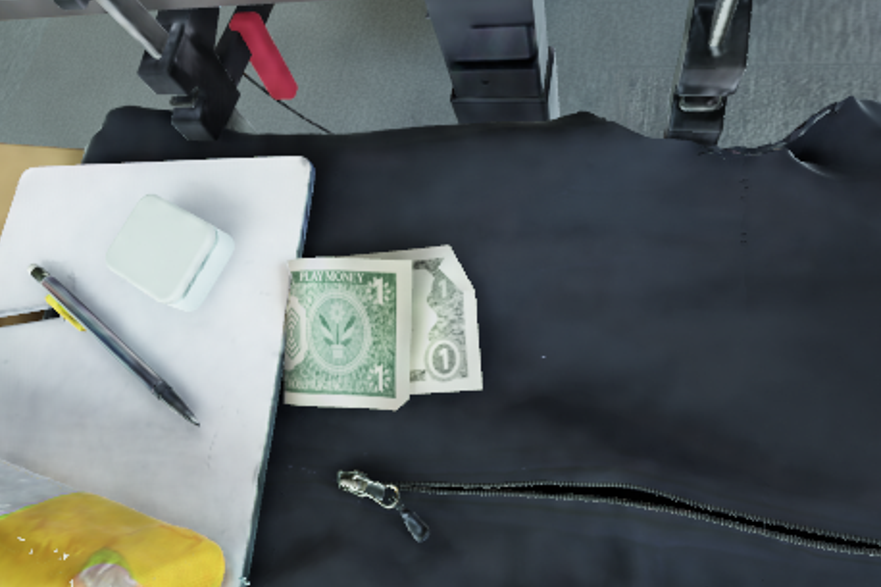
The estimated width of the small rounded box is 0.05 m.
The estimated width of the folded banknote is 0.09 m.
The z-distance from the camera to the small rounded box is 0.28 m.
The folded banknote and the writing utensil differ in depth, and the closer of them is the folded banknote.
